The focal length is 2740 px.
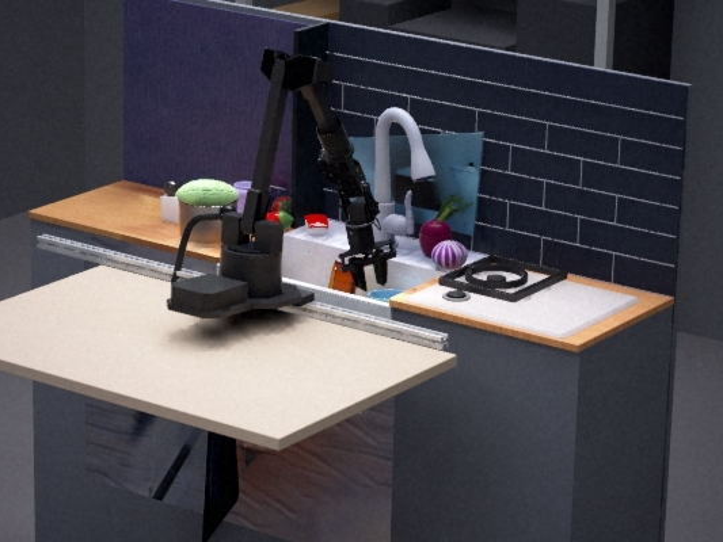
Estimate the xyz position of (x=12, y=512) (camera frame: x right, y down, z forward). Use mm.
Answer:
(-676, 469, 5309)

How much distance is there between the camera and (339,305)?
14.158ft

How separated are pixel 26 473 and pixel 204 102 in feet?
3.712

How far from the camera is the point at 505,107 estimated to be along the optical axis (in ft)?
14.427

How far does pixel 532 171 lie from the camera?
4.396 metres

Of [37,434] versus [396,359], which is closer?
[396,359]

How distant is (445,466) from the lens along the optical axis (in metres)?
4.276

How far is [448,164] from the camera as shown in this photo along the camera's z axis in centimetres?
447.8

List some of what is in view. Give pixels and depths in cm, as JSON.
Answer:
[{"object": "stove burner grate", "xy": [505, 264], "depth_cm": 437.5}, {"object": "dark red onion", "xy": [436, 235], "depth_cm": 442.9}, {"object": "grey faucet handle", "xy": [398, 222], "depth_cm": 447.1}]

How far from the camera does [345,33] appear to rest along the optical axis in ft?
14.920

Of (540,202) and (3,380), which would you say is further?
(3,380)

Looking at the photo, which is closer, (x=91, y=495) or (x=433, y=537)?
(x=433, y=537)

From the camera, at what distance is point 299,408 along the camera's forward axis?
12.569 feet

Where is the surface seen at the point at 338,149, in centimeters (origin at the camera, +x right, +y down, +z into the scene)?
(-3.6, -18.9, 427.0)

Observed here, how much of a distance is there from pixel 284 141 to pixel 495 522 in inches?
31.25

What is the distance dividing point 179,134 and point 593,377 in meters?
0.996

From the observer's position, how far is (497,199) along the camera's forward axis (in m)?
4.449

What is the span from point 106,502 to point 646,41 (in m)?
2.014
